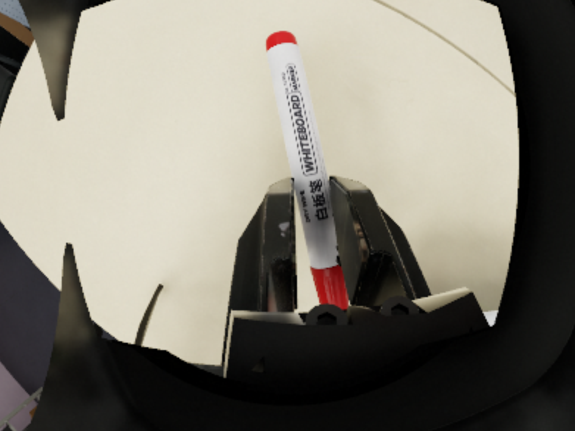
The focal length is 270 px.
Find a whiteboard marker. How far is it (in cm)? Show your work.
Position in the image: (319, 203)
Edges: (286, 152), (321, 145)
Size in pixels = sqrt((321 - 286)**2 + (152 - 145)**2) = 36 px
Physical size ~ 1.4 cm
Distance = focal length * physical size / size in pixels = 270 * 1.4 / 36 = 10.5 cm
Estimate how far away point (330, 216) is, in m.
0.106
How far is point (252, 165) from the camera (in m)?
0.189
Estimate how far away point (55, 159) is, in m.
0.190
